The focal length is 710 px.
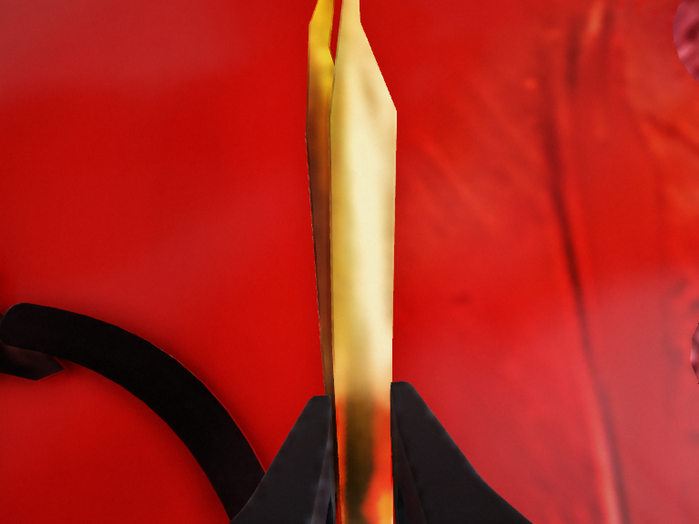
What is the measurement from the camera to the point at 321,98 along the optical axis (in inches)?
5.08

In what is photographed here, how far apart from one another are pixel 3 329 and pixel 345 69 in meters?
0.09

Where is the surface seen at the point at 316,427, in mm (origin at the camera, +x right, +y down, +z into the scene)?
(-5, 23, 99)

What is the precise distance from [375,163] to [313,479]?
0.06 m

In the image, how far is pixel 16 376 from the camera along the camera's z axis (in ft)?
0.50

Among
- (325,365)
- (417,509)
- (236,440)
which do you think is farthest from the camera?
(236,440)

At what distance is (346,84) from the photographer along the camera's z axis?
0.13 meters

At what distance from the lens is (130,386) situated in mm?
150

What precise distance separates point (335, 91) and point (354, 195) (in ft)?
0.07

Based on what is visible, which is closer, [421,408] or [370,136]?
[421,408]

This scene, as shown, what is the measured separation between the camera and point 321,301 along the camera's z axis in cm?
12.0

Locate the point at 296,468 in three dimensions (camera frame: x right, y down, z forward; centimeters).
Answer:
(-0.6, 2.5, 8.7)

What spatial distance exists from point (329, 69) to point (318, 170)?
2.0 centimetres

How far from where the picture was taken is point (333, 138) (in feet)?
0.41

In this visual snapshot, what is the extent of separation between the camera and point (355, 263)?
4.76 inches

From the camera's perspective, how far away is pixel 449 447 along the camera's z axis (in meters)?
0.09

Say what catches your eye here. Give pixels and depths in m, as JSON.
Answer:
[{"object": "gold tweezers", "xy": [342, 190], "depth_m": 0.124}]

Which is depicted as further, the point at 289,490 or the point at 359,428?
the point at 359,428
